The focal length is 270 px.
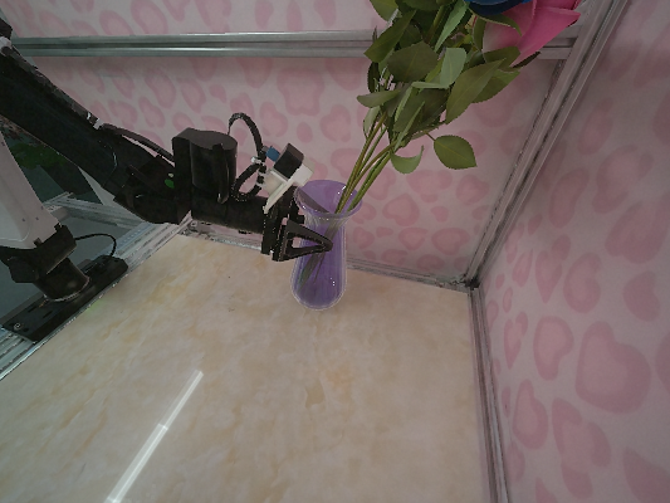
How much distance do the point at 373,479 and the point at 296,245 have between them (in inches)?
20.18

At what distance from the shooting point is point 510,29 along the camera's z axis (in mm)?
150

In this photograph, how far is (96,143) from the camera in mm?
307

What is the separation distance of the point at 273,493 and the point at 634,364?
370 mm

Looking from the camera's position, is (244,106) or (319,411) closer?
(319,411)

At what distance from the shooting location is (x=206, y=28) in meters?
0.444

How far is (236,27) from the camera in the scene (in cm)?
43.0

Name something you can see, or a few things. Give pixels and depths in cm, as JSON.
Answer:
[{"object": "flower", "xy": [465, 87], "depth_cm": 17.9}]

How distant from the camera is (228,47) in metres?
0.424

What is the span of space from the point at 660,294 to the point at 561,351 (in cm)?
11.6

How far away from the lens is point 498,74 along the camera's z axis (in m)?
0.217

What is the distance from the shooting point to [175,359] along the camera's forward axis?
429 mm

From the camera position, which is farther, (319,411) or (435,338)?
(435,338)

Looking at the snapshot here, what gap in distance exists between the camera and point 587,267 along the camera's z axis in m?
0.272

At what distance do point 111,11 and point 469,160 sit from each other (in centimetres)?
67.0

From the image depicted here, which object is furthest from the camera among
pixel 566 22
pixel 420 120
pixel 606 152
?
pixel 606 152

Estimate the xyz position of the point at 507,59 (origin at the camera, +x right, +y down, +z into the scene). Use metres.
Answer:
(0.101, -0.113, 0.159)

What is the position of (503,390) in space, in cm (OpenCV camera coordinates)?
(24.0, 20.0, 38.7)
